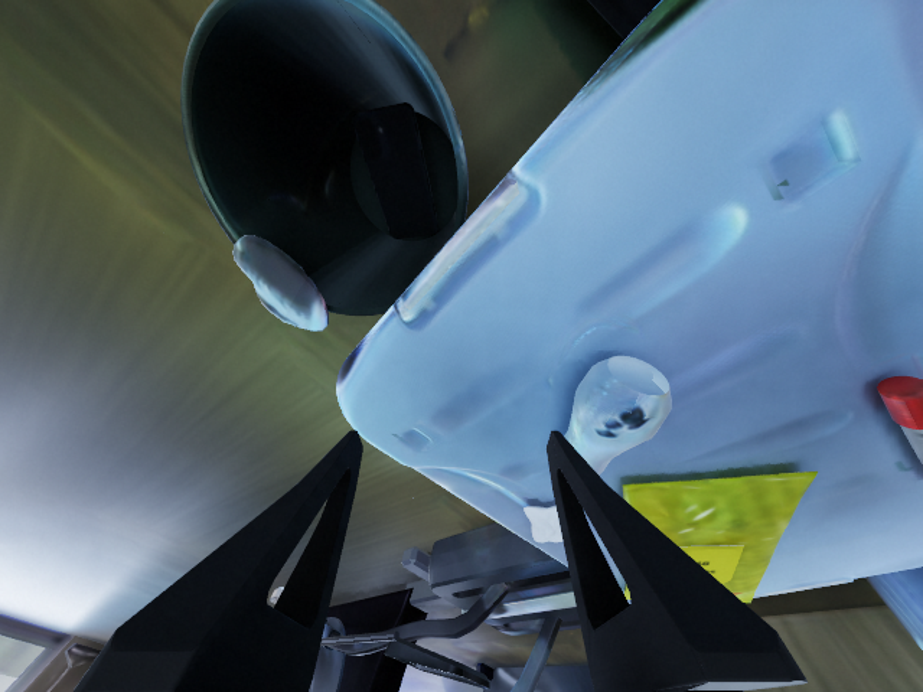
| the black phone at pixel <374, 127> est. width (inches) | 3 |
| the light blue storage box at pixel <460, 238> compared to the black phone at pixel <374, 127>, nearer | light blue storage box |
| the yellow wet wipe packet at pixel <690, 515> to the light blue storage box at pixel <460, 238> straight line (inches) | 13 |
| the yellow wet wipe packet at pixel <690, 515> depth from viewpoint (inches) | 10 |
